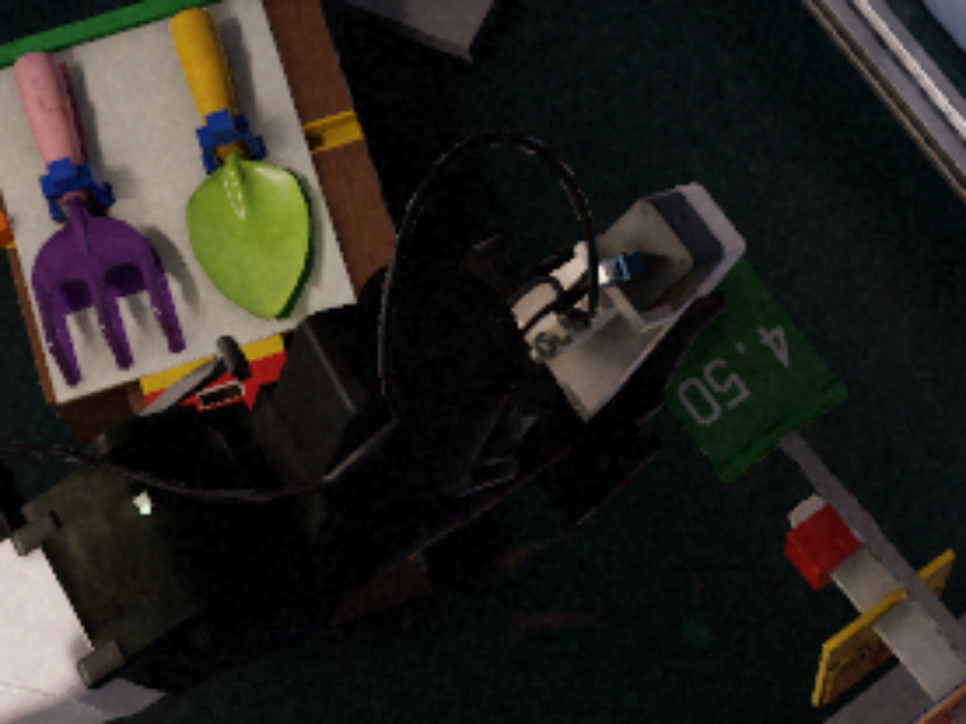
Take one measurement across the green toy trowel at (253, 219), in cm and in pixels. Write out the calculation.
Physical span ≈ 8.3 cm
Edge pixels: (219, 289), (279, 168)
Span in pixels = √((279 − 219)² + (289 − 168)²) = 135 px
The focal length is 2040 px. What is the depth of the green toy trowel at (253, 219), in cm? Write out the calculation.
Depth = focal length × physical span ÷ span in pixels = 2040 × 8.3 ÷ 135 = 125.4 cm
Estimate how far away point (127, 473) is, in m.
0.674
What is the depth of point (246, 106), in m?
1.220
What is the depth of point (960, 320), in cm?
126.1
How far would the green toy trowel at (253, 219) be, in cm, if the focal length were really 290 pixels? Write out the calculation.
Depth = focal length × physical span ÷ span in pixels = 290 × 8.3 ÷ 135 = 17.8 cm
